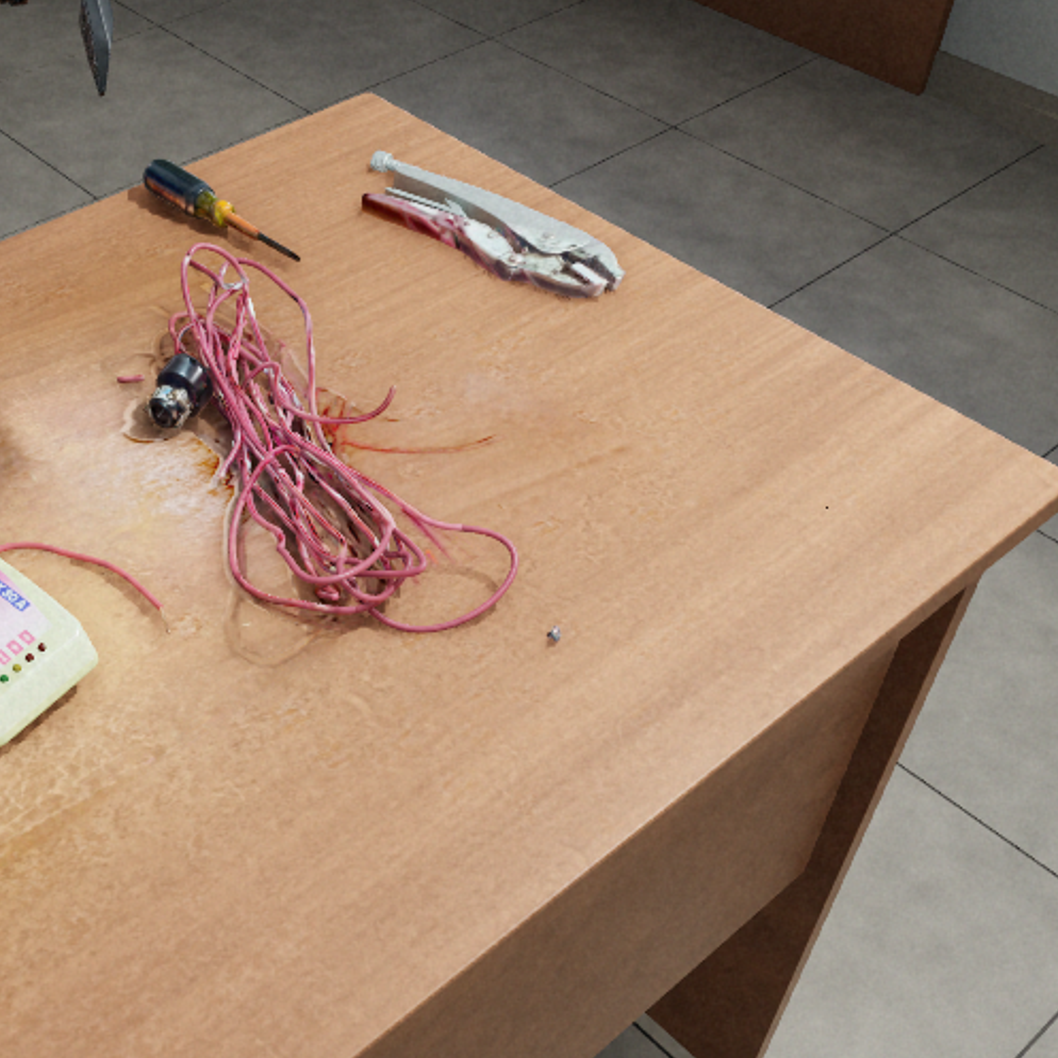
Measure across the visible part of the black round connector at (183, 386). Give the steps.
Real size ≈ 4.3 cm
Edge pixels: (151, 419), (204, 366)
Size in pixels = √((204 - 151)² + (419 - 366)²) = 75 px
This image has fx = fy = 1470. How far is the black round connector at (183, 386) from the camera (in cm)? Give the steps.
Distance from the camera = focal length · real size / size in pixels = 1470 · 4.3 / 75 = 84.3 cm
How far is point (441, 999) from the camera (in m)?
0.61
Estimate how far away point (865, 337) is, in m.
2.17
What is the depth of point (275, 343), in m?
0.91
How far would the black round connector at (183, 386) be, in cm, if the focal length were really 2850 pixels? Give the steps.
Distance from the camera = focal length · real size / size in pixels = 2850 · 4.3 / 75 = 163.4 cm
